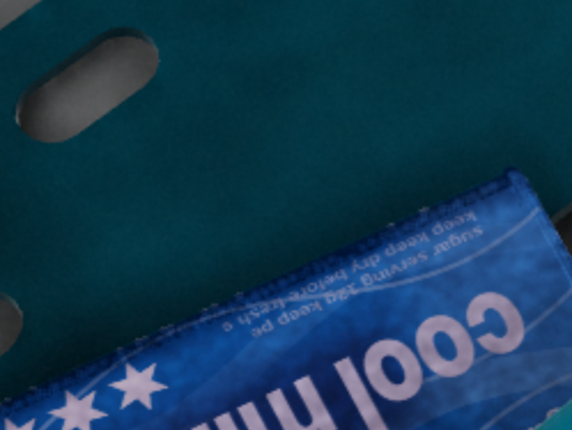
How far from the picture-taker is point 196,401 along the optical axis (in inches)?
27.42

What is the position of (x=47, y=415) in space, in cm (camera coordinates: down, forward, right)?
(2.3, 69.7, -2.8)

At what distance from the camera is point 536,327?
69.8 centimetres

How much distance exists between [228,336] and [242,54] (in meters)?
0.050

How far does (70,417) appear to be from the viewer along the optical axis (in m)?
0.696

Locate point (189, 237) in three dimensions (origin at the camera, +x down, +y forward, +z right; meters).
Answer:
(0.003, 0.725, -0.012)

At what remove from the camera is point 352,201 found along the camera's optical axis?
72.6 cm

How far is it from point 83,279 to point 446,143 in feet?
0.157

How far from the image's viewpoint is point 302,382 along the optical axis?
697mm

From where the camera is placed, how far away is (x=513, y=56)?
0.734m

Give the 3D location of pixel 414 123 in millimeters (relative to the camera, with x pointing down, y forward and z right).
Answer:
(-11, 731, 16)

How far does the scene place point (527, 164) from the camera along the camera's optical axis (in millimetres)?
727

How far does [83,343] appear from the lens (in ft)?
2.360

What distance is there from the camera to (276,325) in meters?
0.700
